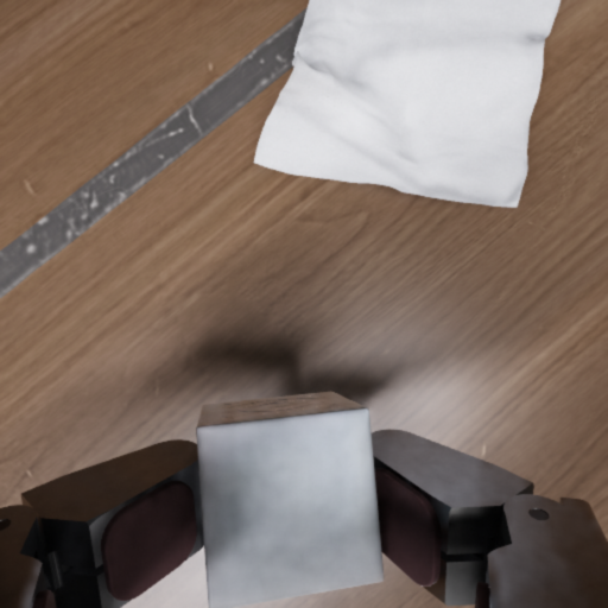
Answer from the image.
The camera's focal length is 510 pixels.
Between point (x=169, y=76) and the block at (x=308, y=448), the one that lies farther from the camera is point (x=169, y=76).
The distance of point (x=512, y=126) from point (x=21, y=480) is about 33.3 cm.
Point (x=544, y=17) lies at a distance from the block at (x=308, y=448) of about 28.2 cm.
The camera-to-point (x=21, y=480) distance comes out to 27.5 cm.
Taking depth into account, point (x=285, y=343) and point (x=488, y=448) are 12.5 cm apart.
